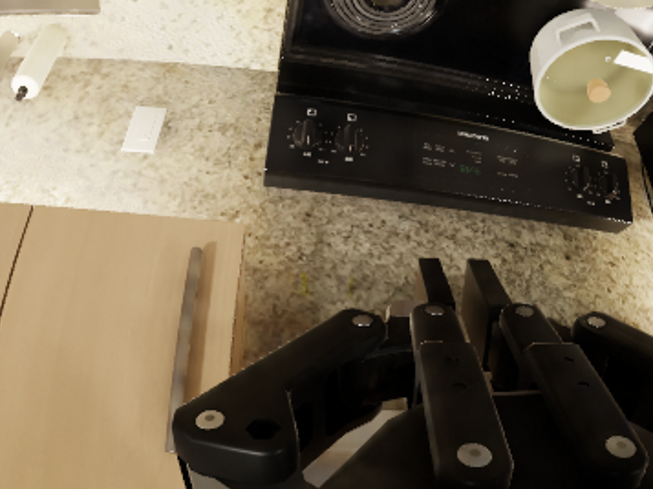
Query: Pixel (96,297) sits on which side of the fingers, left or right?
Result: left
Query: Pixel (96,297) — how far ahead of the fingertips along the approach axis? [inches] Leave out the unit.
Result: 11
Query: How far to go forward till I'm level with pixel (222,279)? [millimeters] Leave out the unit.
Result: 318
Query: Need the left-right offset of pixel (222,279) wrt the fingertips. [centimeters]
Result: 18 to the left
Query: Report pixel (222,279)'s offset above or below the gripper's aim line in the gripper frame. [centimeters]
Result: 14 down
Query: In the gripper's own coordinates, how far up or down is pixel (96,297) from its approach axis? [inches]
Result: 5 down
